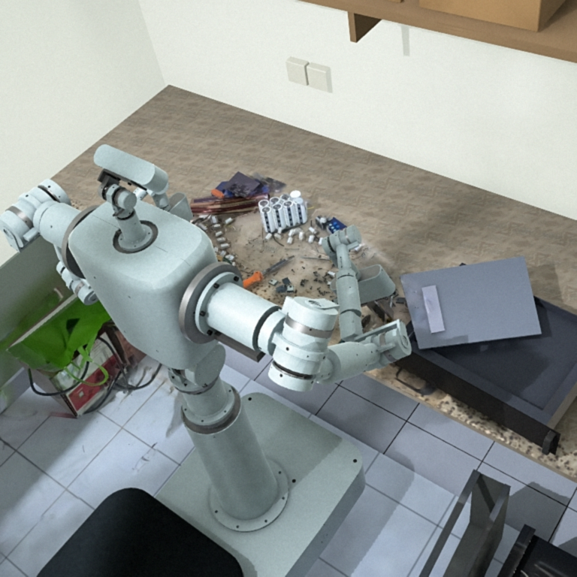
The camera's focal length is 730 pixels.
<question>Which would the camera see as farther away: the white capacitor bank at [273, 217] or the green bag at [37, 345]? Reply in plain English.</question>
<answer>That would be the green bag.</answer>
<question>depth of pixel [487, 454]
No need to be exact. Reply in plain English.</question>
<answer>I'd estimate 2.6 m.</answer>
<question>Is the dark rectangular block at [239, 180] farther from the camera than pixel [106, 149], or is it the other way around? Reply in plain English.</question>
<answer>My answer is the dark rectangular block at [239, 180].</answer>
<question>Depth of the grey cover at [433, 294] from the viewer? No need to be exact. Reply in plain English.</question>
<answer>It's 1.9 m away.</answer>
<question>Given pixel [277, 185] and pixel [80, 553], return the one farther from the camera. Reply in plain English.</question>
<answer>Pixel [277, 185] is farther.</answer>
